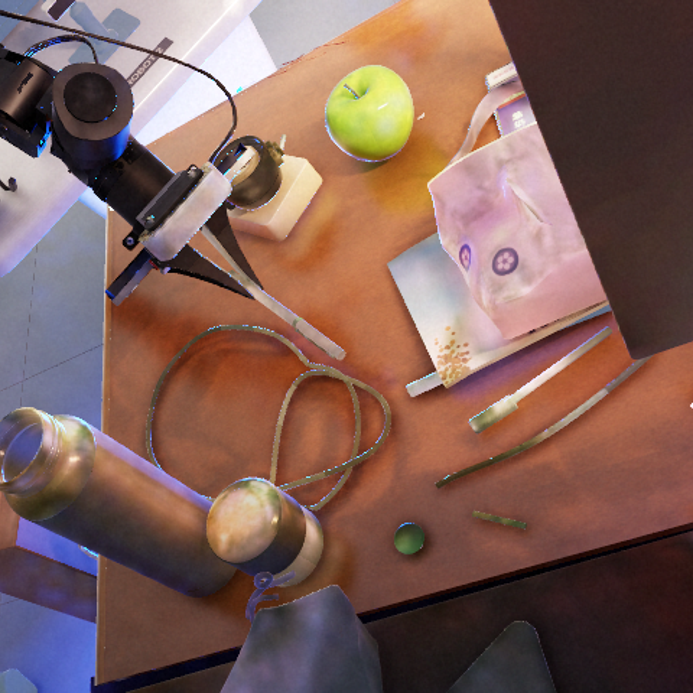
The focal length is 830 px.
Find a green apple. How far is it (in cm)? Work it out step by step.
Location: (361, 114)
Endpoints: (338, 147), (404, 81)
Size in pixels = √((404 - 338)² + (147 - 81)²) = 93 px
Physical size ≈ 7.8 cm
Distance = focal length × physical size / size in pixels = 830 × 7.8 / 93 = 69.6 cm
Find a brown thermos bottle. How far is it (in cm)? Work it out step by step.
Location: (171, 537)
Endpoints: (89, 549), (135, 454)
Size in pixels = √((135 - 89)² + (549 - 454)²) = 106 px
Physical size ≈ 6.9 cm
Distance = focal length × physical size / size in pixels = 830 × 6.9 / 106 = 54.0 cm
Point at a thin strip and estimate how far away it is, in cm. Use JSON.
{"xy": [555, 428], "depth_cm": 54.6}
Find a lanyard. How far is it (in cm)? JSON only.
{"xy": [480, 111], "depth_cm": 70.8}
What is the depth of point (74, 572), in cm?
79.0
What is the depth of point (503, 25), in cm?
25.5
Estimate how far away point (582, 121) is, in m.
0.287
